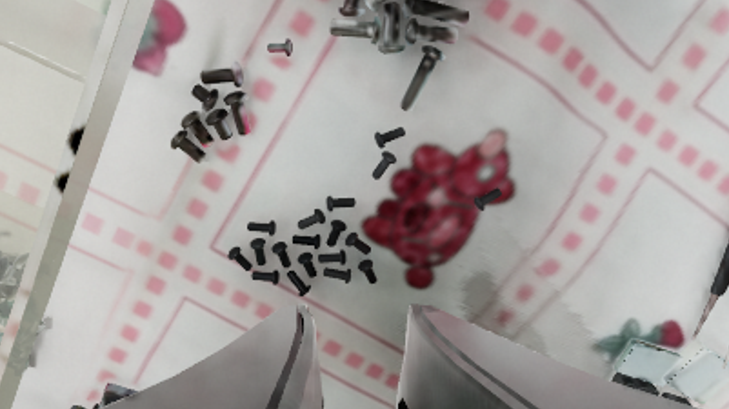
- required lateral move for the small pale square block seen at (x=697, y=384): right
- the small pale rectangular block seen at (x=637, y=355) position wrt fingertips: right by 3 in; down by 2 in; forward by 3 in
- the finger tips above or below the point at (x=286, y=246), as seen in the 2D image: below
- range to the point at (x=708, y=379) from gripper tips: 5 in
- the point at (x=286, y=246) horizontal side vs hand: left
